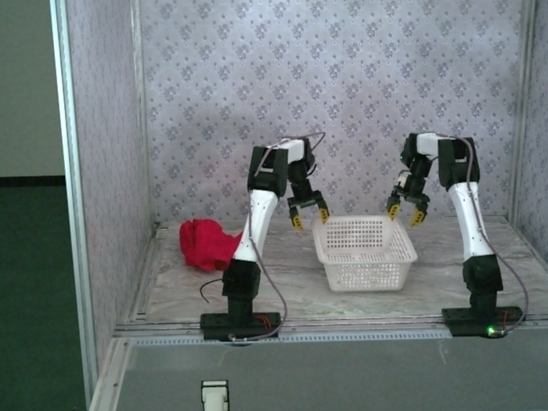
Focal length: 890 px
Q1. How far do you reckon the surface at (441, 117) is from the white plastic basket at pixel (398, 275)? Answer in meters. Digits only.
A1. 0.72

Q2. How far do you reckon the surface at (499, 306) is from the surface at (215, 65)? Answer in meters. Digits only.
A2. 1.15

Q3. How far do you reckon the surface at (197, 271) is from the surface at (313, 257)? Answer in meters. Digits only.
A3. 0.35

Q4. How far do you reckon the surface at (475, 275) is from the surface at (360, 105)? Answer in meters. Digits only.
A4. 0.86

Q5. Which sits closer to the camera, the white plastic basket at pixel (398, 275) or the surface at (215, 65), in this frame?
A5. white plastic basket at pixel (398, 275)

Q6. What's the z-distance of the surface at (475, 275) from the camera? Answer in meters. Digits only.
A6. 2.18

